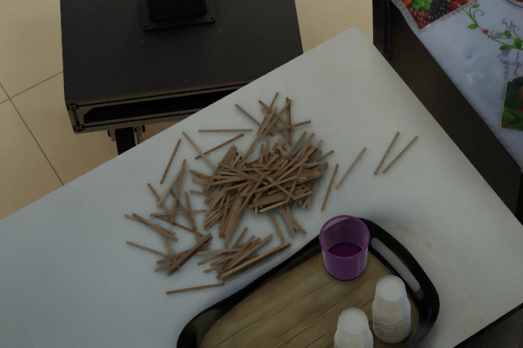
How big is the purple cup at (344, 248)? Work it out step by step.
Physical size ≈ 12.6 cm
Edge pixels: (344, 215), (344, 281)
Apparent size = 281 - 215 = 66 px
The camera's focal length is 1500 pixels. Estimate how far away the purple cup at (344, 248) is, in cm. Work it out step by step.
Depth = focal length × physical size / apparent size = 1500 × 12.6 / 66 = 286.4 cm
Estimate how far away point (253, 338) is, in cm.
269.5
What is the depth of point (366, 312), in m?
2.717
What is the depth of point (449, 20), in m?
3.007
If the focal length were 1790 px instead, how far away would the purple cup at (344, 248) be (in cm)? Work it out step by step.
Depth = focal length × physical size / apparent size = 1790 × 12.6 / 66 = 341.7 cm
